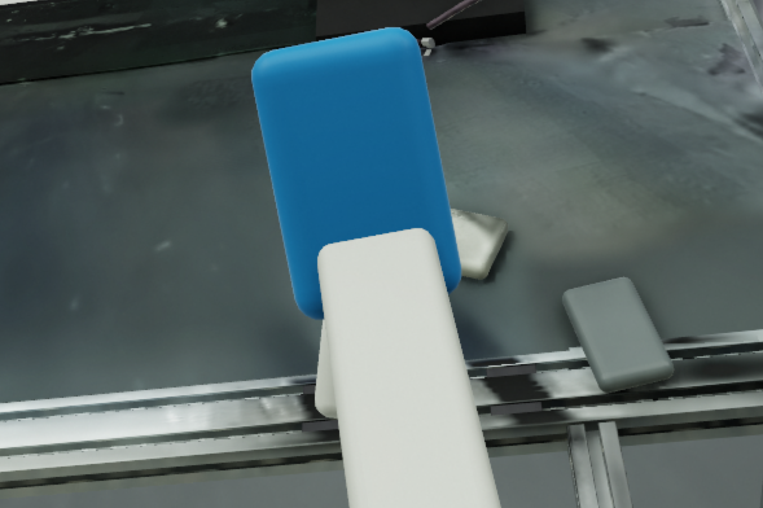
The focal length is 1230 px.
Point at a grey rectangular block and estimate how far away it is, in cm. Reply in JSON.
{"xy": [612, 345], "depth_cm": 77.3}
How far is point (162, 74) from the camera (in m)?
1.099
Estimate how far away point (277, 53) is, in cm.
33.9
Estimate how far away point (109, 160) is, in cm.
101.8
